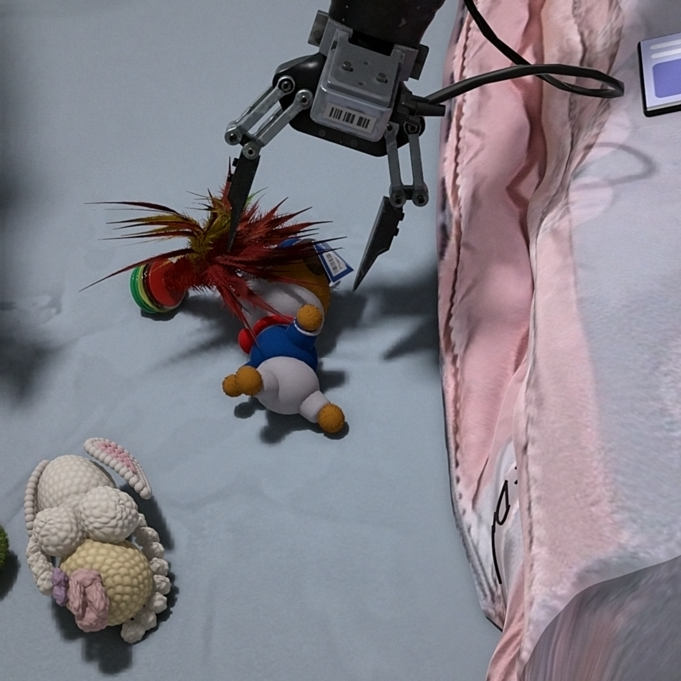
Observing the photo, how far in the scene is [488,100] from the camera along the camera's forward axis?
1278 mm

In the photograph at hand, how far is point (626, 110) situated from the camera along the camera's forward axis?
1.129 meters

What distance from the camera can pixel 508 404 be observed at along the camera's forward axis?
41.65 inches

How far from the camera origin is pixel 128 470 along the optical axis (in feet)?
3.469

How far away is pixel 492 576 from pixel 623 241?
0.644 ft

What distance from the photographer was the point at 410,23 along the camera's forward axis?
3.426 feet

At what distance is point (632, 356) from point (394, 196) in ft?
0.715

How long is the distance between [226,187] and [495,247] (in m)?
0.180

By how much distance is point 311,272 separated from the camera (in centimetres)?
113.7

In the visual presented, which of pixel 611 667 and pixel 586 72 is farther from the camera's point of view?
pixel 586 72

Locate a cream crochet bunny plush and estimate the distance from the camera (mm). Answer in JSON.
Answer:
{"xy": [114, 571], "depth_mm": 1016}

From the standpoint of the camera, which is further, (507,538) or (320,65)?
(320,65)

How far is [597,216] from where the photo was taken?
102.9 cm

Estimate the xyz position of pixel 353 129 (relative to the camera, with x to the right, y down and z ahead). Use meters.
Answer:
(0.007, -0.116, 1.017)

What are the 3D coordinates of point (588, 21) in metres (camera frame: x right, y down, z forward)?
(0.170, -0.219, 1.270)

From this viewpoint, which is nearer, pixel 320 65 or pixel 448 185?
pixel 320 65

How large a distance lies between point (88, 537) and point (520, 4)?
540 millimetres

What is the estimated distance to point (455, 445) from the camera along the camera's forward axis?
1.092 meters
